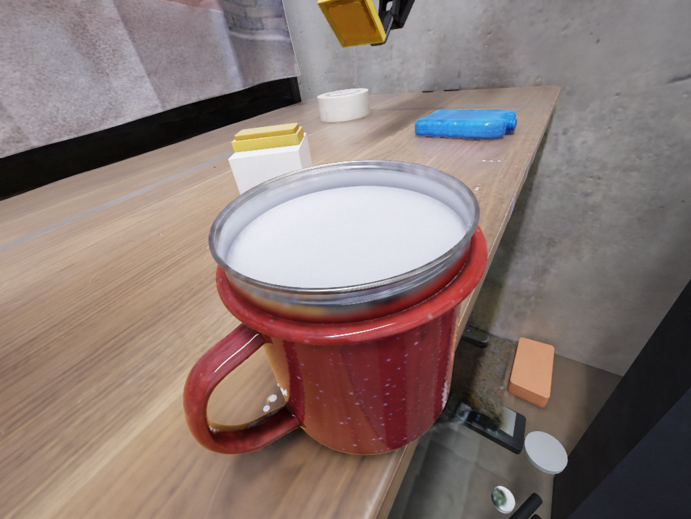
Which one is closer to the lens, the surface at (241, 470) or the orange block at (532, 387), in this image?
The surface at (241, 470).
6 cm: is the red cup at (403, 388) farther than that from the camera?
Yep.
Which one's nearer, the cream tape roll at (354, 101) or the small yellow block at (272, 134)?
The small yellow block.
